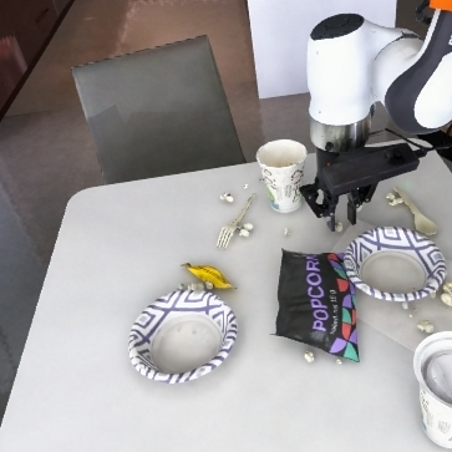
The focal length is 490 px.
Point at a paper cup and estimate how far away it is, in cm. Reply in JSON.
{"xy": [447, 427], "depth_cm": 53.3}
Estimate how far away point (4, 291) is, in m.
1.815
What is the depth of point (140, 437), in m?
0.613
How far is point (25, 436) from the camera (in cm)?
62.7
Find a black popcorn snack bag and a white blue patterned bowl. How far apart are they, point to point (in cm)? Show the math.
Black popcorn snack bag: at (328, 309), depth ≈ 68.8 cm
White blue patterned bowl: at (161, 346), depth ≈ 71.2 cm
Difference across the image ≈ 24.5 cm
Depth difference = 71.2 − 68.8 = 2.4 cm
Total distance = √(difference across the image² + depth difference²) = √(24.5² + 2.4²) = 24.6 cm
